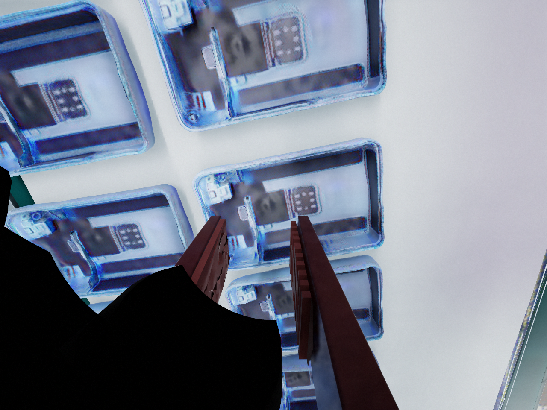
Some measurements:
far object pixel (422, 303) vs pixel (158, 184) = pixel (422, 303)
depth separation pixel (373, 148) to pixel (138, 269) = 4.1cm
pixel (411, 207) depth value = 14.9cm
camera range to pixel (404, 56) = 11.9cm
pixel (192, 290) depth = 1.6cm
